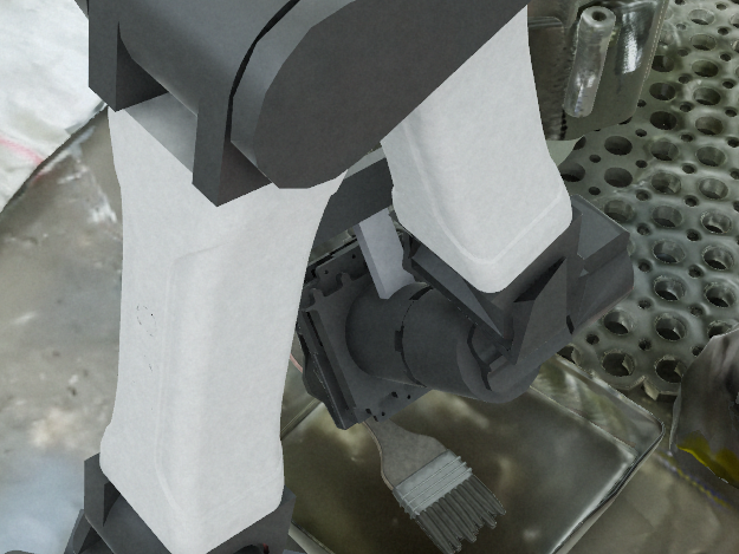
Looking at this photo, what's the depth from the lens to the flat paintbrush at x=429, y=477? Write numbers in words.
seven hundred forty-five millimetres

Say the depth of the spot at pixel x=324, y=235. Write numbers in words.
six hundred forty-one millimetres

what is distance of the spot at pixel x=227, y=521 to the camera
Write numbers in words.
four hundred eighty-five millimetres

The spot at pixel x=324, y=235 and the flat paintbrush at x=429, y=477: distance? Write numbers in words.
one hundred eighty-seven millimetres

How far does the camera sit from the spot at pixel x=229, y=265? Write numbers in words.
three hundred eighty-three millimetres

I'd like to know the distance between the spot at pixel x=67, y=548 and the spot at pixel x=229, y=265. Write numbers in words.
three hundred twenty-five millimetres

